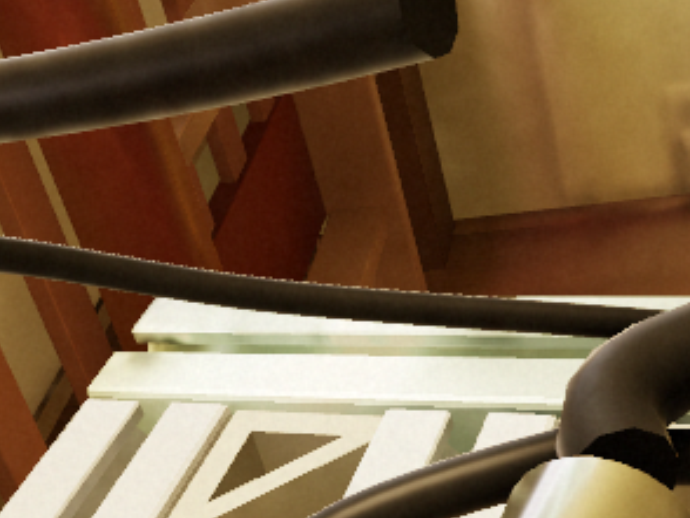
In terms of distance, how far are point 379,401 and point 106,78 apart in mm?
217

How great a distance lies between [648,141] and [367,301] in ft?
5.052

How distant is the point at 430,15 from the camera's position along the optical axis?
7.0cm

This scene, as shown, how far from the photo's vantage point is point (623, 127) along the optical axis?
5.545ft

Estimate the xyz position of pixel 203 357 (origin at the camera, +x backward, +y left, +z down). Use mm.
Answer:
(-322, 33, 23)

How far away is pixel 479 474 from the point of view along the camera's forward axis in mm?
186

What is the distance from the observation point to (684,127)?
1676 millimetres

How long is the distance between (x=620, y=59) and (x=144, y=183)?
0.994m

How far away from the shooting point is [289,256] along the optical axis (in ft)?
3.887

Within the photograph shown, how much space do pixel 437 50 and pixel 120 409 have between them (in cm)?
25.6

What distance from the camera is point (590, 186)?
5.725 ft

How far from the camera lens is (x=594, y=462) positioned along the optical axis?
16.2 cm

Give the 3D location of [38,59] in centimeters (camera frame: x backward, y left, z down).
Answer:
(-8.5, 1.9, -1.2)

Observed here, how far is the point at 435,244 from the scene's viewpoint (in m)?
1.694

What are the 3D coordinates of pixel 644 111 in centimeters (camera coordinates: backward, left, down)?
(-167.3, -36.8, -18.2)

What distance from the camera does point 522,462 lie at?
0.186 m
